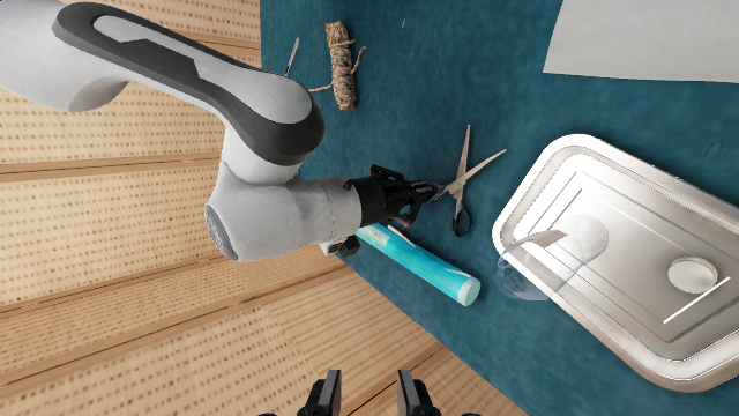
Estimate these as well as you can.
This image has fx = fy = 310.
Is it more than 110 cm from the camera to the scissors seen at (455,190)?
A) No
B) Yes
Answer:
A
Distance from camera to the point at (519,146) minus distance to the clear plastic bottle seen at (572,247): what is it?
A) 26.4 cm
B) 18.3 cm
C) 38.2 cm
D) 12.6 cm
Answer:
D
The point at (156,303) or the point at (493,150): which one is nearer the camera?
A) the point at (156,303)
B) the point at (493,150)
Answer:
B
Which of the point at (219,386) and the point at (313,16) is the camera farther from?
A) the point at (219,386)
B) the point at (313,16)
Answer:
A
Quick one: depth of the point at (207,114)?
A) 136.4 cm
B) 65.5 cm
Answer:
A
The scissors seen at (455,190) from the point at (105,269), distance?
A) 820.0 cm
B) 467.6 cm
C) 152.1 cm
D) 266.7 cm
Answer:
C
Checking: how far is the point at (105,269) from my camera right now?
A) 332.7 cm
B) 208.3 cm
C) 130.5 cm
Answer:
C
